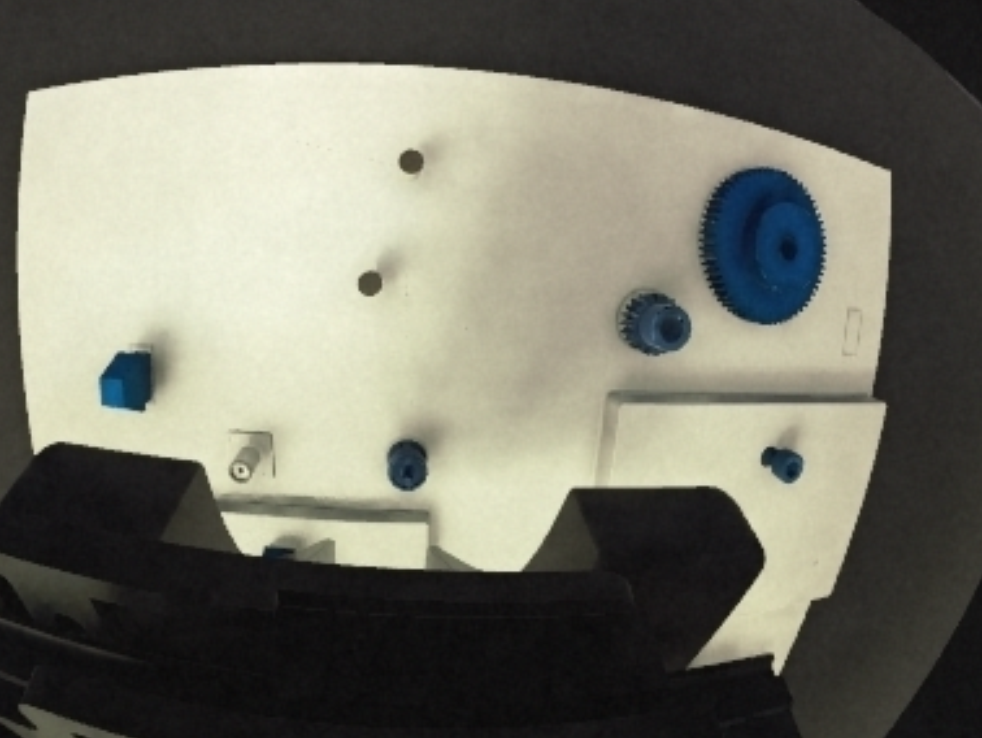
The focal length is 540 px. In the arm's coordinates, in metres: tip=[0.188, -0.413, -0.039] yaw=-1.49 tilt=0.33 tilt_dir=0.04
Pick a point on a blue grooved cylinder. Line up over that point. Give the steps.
Blue grooved cylinder: at (409, 471)
Where the gripper would land: (382, 495)
Error right in the picture ≈ 0.008 m
Error up in the picture ≈ 0.017 m
Picture right, in the arm's axes = (cos(yaw), sin(yaw)) = (cos(-1.49), sin(-1.49)) = (0.081, -0.997)
Picture up, in the arm's axes = (-sin(yaw), cos(yaw)) = (0.997, 0.081)
Move = error right × picture right + error up × picture up = 0.008 × (0.081, -0.997) + 0.017 × (0.997, 0.081) = (0.018, -0.007) m
Target = tip + move = (0.188, -0.413) + (0.018, -0.007) = (0.206, -0.420) m
Length of the move = √(0.018² + (-0.007)²) = 0.019 m
Lined up before the move (within 0.02 m)? 0.019 < 0.02, so yes
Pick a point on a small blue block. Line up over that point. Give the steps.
Small blue block: at (118, 383)
Where the gripper would land: (382, 495)
Error right in the picture ≈ -0.089 m
Error up in the picture ≈ 0.042 m
Picture right, in the arm's axes = (cos(yaw), sin(yaw)) = (cos(-1.49), sin(-1.49)) = (0.081, -0.997)
Picture up, in the arm's axes = (-sin(yaw), cos(yaw)) = (0.997, 0.081)
Move = error right × picture right + error up × picture up = -0.089 × (0.081, -0.997) + 0.042 × (0.997, 0.081) = (0.035, 0.092) m
Target = tip + move = (0.188, -0.413) + (0.035, 0.092) = (0.223, -0.321) m
Length of the move = √(0.035² + 0.092²) = 0.098 m
Lined up before the move (within 0.02 m)? 0.098 ≥ 0.02, so no
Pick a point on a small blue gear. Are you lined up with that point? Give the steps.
Small blue gear: at (663, 331)
Where the gripper would land: (382, 495)
Error right in the picture ≈ 0.096 m
Error up in the picture ≈ 0.069 m
Picture right, in the arm's axes = (cos(yaw), sin(yaw)) = (cos(-1.49), sin(-1.49)) = (0.081, -0.997)
Picture up, in the arm's axes = (-sin(yaw), cos(yaw)) = (0.997, 0.081)
Move = error right × picture right + error up × picture up = 0.096 × (0.081, -0.997) + 0.069 × (0.997, 0.081) = (0.077, -0.090) m
Target = tip + move = (0.188, -0.413) + (0.077, -0.090) = (0.265, -0.503) m
Length of the move = √(0.077² + (-0.090)²) = 0.118 m
Lined up (within 0.02 m)? 0.118 ≥ 0.02, so no
